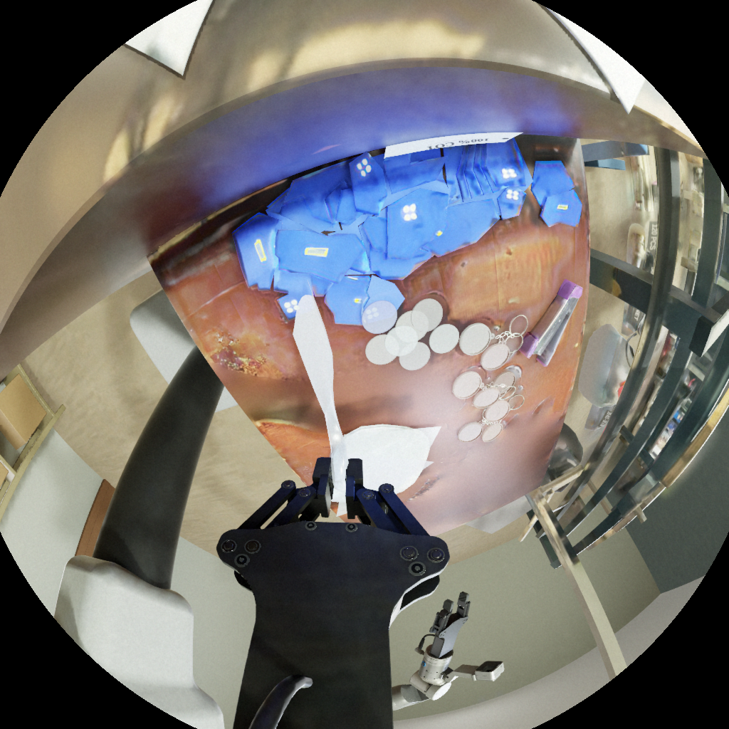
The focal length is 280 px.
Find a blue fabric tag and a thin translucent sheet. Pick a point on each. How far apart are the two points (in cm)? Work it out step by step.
Blue fabric tag: pixel (374, 233), depth ≈ 22.3 cm
Thin translucent sheet: pixel (318, 343), depth ≈ 15.5 cm
Gap in the image plane ≈ 10.8 cm
Depth gap = 22.3 − 15.5 = 6.8 cm
Distance = √(gap in the image plane² + depth gap²) = √(10.8² + 6.8²) = 12.8 cm
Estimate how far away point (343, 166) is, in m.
0.187
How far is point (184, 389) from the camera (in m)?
0.491
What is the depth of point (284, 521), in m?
0.101
